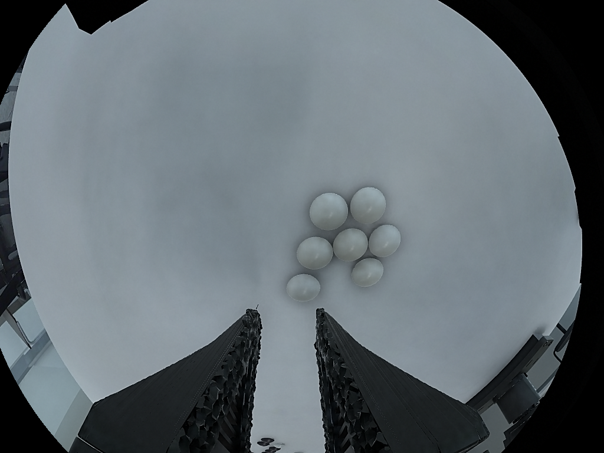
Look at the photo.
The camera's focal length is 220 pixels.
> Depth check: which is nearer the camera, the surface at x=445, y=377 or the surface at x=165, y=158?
the surface at x=165, y=158
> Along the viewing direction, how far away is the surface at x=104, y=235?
approx. 10.0cm
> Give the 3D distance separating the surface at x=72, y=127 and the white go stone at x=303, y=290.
approx. 17.1cm
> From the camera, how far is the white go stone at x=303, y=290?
approx. 10.7cm
